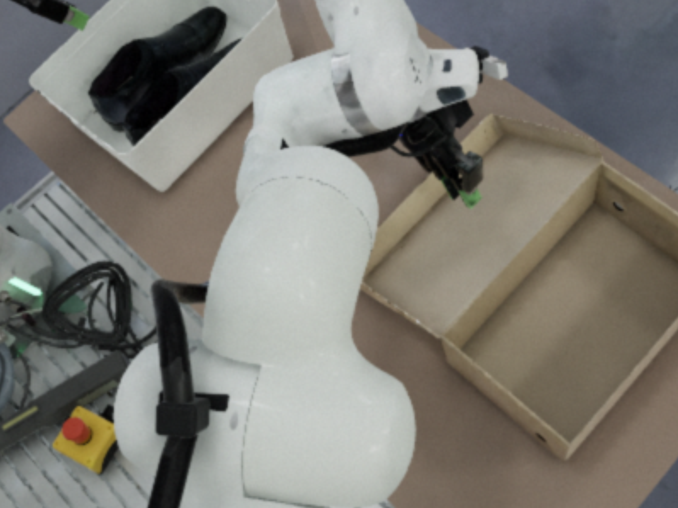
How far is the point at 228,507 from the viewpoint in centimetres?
60.0

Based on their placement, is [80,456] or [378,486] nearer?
[378,486]

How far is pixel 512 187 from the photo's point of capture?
3.832ft

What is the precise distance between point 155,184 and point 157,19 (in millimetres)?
308

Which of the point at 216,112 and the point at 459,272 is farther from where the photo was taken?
the point at 216,112

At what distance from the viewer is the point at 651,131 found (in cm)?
217.3

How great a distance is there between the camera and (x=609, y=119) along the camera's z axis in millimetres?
2211

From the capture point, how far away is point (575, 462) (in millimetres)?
1067

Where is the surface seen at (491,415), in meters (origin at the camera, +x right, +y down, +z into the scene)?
(0.207, 0.218, 1.113)

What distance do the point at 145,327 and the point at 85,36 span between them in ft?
1.557

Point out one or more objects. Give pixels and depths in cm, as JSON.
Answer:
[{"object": "brown cardboard shoe box", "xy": [593, 306], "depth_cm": 114.0}, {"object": "emergency stop button", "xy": [89, 437], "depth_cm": 128.1}]

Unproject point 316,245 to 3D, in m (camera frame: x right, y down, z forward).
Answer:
(-0.015, -0.006, 0.591)

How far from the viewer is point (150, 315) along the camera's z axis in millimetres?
1413

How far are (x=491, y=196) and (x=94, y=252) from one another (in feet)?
2.348

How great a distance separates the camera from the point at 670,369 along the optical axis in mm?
1088

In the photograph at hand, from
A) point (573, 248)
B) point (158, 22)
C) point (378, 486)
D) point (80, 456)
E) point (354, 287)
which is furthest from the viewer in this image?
point (158, 22)

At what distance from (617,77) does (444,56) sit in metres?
1.479

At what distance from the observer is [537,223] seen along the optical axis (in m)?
1.085
